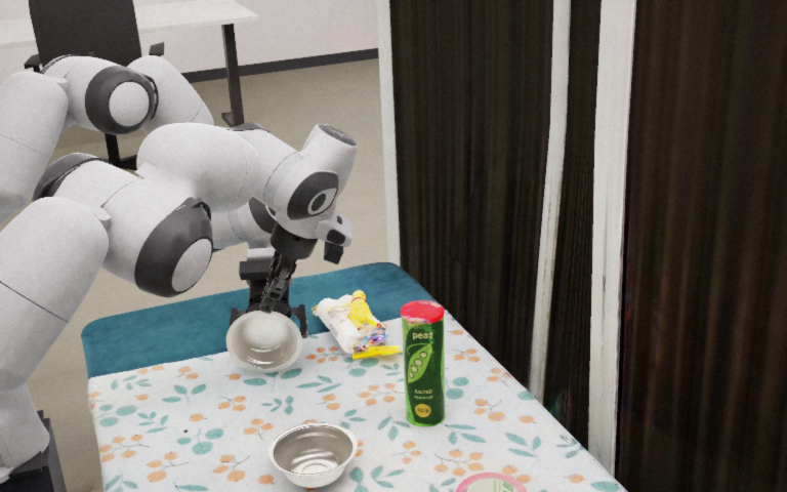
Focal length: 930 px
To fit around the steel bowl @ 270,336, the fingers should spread 13 cm.
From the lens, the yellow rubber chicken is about 173 cm away.
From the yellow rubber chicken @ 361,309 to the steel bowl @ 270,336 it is 18 cm.
